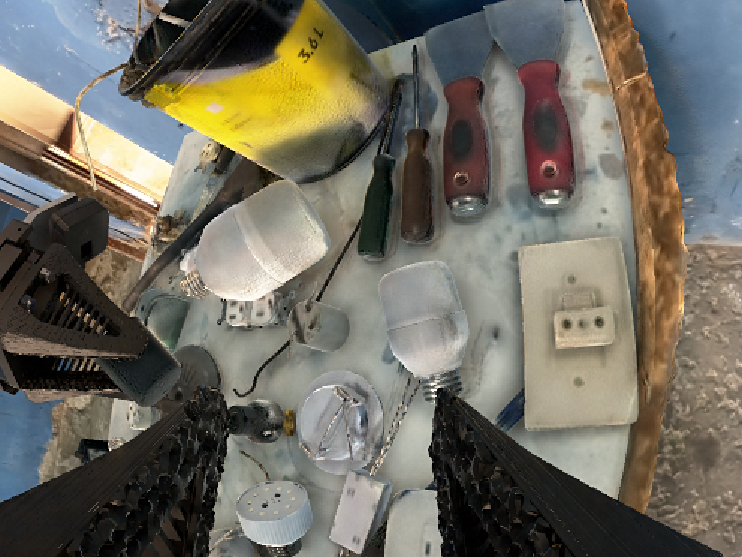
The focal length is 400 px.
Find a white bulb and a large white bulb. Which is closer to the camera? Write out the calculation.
White bulb: at (442, 321), depth: about 21.3 cm
Large white bulb: at (277, 223), depth: about 28.8 cm
Depths: 21.3 < 28.8
Closer: white bulb
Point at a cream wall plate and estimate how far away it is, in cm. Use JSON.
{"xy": [578, 297], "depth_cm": 19.6}
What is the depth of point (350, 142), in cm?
34.0
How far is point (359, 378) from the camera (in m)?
0.280
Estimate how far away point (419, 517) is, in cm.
19.7
